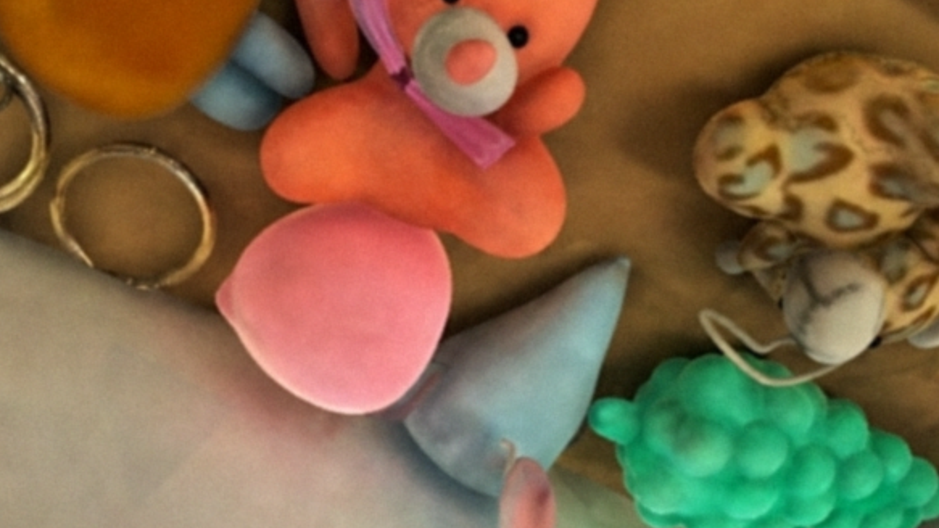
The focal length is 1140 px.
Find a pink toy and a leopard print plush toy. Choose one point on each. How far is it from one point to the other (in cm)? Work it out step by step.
Pink toy: at (353, 327), depth: about 20.3 cm
Leopard print plush toy: at (844, 206), depth: about 20.1 cm
Difference in the image plane: about 8.9 cm
Depth difference = 20.3 - 20.1 = 0.2 cm
Total distance = sqrt(difference in the image plane^2 + depth difference^2) = sqrt(8.9^2 + 0.2^2) = 8.9 cm
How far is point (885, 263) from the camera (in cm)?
20.7
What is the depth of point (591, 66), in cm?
21.4
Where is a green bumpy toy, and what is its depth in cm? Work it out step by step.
Position in the image: (772, 474)
Edges: (616, 449), (909, 449)
Apparent size = 909 - 616 = 293 px
Physical size: about 6.3 cm
Depth = focal length * physical size / apparent size = 1140 * 6.3 / 293 = 24.5 cm
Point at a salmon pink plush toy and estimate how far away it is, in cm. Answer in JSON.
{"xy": [504, 20], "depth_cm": 17.7}
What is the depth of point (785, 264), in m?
0.219
